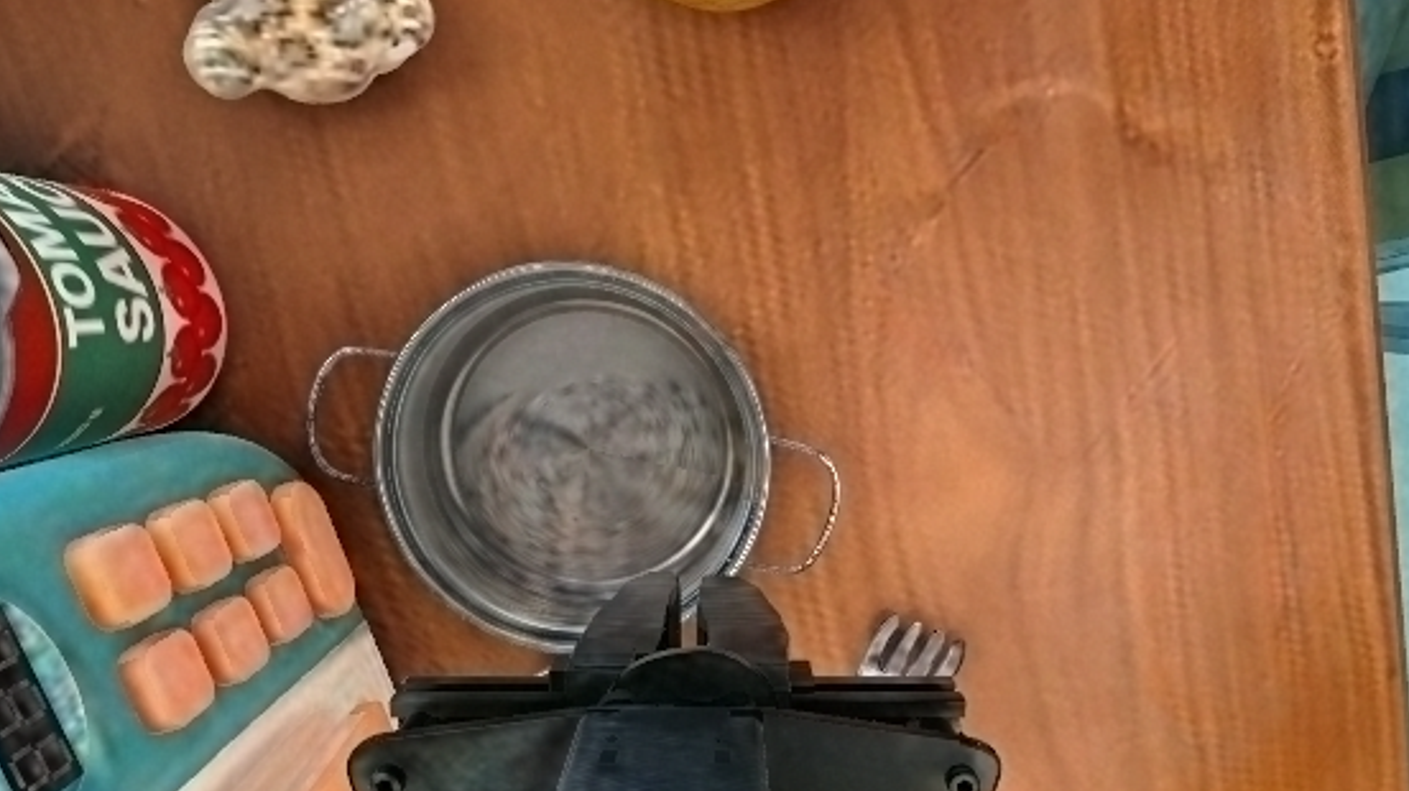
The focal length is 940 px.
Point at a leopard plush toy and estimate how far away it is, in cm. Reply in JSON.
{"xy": [333, 26], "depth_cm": 21.6}
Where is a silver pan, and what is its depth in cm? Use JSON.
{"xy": [539, 486], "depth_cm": 26.6}
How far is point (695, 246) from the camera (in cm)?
25.1
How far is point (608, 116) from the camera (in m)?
0.244
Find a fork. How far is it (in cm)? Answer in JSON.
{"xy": [899, 651], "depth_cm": 27.5}
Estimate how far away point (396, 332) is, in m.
0.258
